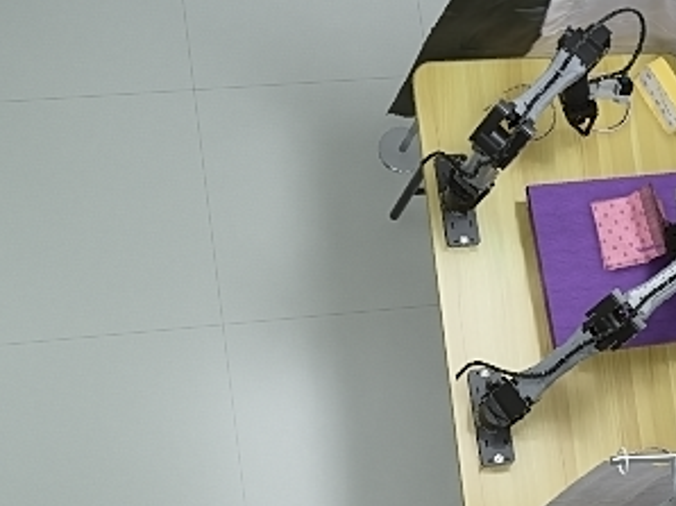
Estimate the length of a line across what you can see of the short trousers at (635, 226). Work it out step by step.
Real span ≈ 14.8 cm
Opposite edges: (599, 239), (666, 216)
Apparent span = sqrt((666 - 599)^2 + (239 - 216)^2) = 71 px
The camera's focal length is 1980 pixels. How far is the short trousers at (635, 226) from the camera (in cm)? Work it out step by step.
Depth = focal length * real span / apparent span = 1980 * 14.8 / 71 = 412.7 cm
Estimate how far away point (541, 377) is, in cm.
384.2
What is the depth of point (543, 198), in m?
4.090
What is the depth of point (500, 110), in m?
3.703
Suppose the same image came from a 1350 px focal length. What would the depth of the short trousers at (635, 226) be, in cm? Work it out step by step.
Depth = focal length * real span / apparent span = 1350 * 14.8 / 71 = 281.4 cm
